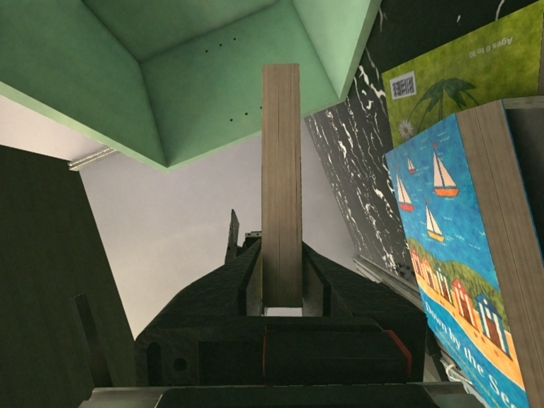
Query: Depth of the spot at pixel [54, 20] from the viewer?
Result: 9.3 in
Query: Depth of the spot at pixel [428, 84] from the viewer?
Result: 6.6 in
Query: Depth of the spot at pixel [159, 268] from the viewer?
Result: 32.5 in
Query: Depth of the spot at pixel [419, 103] from the viewer?
Result: 7.2 in
Query: Depth of the spot at pixel [485, 201] from the viewer?
Result: 4.1 in
Query: Depth of the spot at pixel [253, 219] from the viewer?
Result: 31.7 in
Query: camera to the spot at pixel [387, 30] distance pls
Result: 8.5 in
